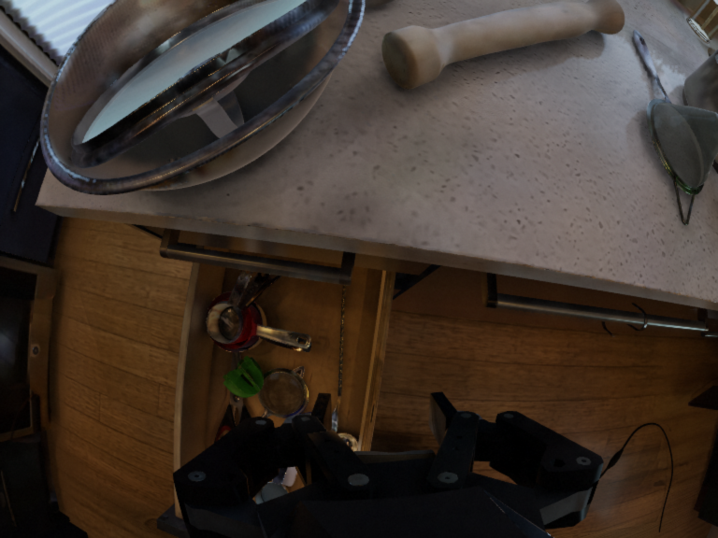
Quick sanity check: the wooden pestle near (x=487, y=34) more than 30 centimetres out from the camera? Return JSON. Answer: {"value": false}
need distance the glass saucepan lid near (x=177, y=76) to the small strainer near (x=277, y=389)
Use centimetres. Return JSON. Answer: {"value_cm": 40.4}
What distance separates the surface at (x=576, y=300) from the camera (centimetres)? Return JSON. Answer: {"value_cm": 36.8}
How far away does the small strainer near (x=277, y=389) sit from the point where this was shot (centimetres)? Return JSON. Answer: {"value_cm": 44.0}
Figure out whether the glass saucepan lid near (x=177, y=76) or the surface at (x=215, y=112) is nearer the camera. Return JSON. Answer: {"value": "surface at (x=215, y=112)"}
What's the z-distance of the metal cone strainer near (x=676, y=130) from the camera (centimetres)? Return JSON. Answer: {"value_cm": 16.9}
